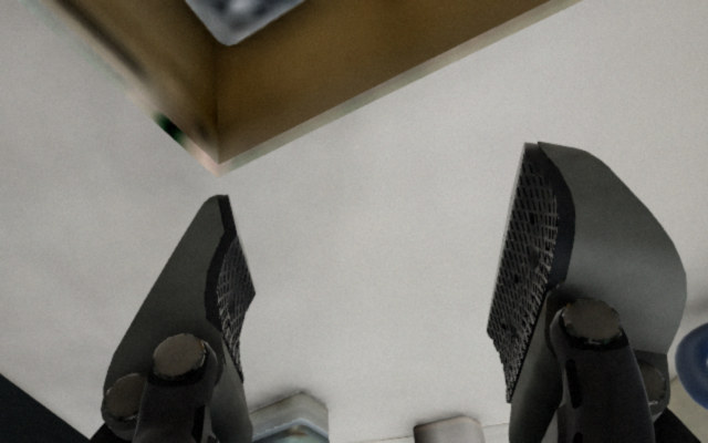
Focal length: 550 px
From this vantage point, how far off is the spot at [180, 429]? 75 millimetres
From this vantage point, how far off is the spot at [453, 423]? 469 millimetres
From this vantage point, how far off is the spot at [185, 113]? 162 millimetres
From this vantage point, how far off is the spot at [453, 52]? 141 millimetres
